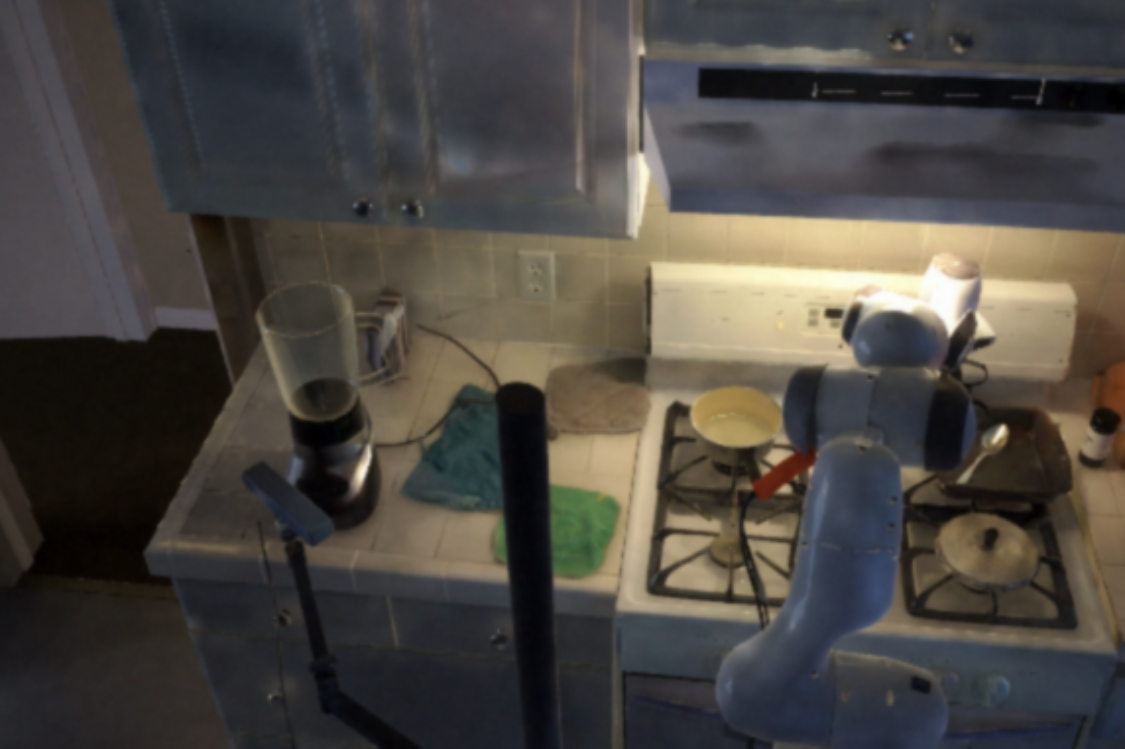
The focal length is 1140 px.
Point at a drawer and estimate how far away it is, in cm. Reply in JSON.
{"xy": [244, 608], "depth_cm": 193.6}
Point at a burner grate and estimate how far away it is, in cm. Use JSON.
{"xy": [681, 409], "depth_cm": 212.1}
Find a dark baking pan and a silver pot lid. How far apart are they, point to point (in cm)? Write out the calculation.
Dark baking pan: pixel (1037, 478), depth ≈ 195.1 cm
Silver pot lid: pixel (998, 559), depth ≈ 178.0 cm
Gap in the image plane ≈ 16.6 cm
Depth gap = 195.1 - 178.0 = 17.1 cm
Straight-line distance = √(gap in the image plane² + depth gap²) = √(16.6² + 17.1²) = 23.8 cm
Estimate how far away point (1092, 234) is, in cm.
200.3
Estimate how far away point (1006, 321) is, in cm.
200.0
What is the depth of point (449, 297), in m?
2.245
